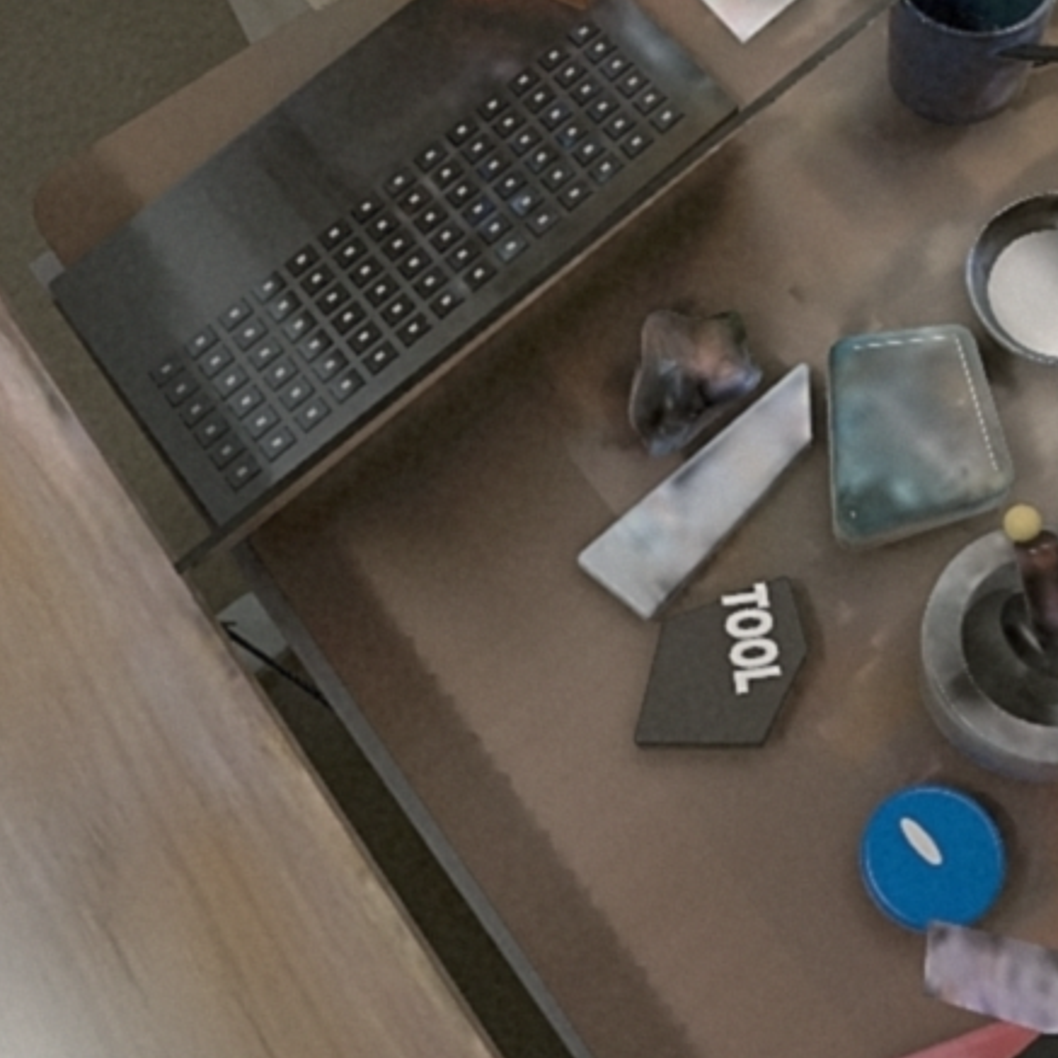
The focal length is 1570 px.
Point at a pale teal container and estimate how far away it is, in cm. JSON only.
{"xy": [923, 429], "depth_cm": 74.1}
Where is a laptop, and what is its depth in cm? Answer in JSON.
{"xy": [320, 245], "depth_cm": 83.7}
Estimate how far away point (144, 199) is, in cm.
87.4
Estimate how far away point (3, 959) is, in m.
0.603
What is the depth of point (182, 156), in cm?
88.4
